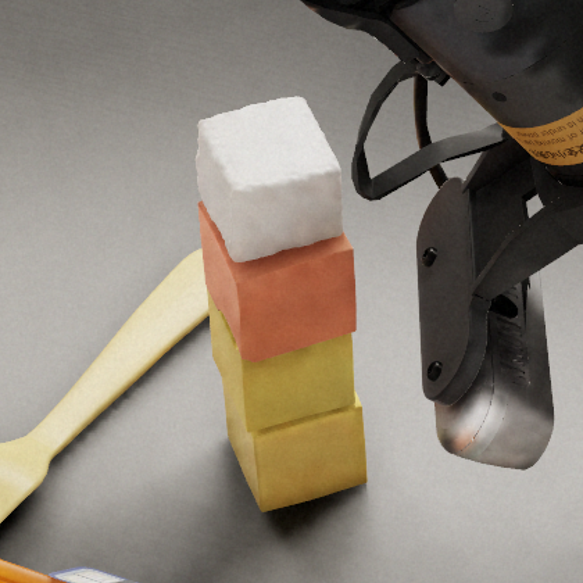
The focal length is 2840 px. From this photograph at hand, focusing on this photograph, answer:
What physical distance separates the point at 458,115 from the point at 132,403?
168mm

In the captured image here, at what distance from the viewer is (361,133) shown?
0.739 meters

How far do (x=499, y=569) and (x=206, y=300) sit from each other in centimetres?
13.9

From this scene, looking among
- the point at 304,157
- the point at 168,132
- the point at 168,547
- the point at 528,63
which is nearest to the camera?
the point at 528,63

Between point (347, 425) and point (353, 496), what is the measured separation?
28 millimetres

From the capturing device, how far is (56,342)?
2.967ft

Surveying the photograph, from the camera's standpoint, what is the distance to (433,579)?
831mm

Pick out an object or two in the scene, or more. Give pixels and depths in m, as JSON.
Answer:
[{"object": "yellow cube", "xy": [274, 476], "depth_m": 0.842}, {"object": "white cube", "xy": [283, 176], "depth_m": 0.765}, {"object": "salmon cube", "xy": [258, 300], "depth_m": 0.783}, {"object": "yellow fork", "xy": [160, 317], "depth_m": 0.901}]

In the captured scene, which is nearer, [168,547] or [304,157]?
[304,157]

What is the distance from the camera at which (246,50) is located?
1.002 meters

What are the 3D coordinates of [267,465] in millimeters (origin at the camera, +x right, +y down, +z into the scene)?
(-7, 51, 837)

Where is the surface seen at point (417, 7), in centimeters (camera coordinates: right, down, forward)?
(3.0, -6.7, 67.4)

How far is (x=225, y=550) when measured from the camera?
33.12 inches

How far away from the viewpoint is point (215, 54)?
39.40 inches

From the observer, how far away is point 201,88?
988 mm

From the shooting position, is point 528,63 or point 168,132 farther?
point 168,132

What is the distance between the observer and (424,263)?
77.2 cm

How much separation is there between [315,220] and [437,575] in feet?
0.397
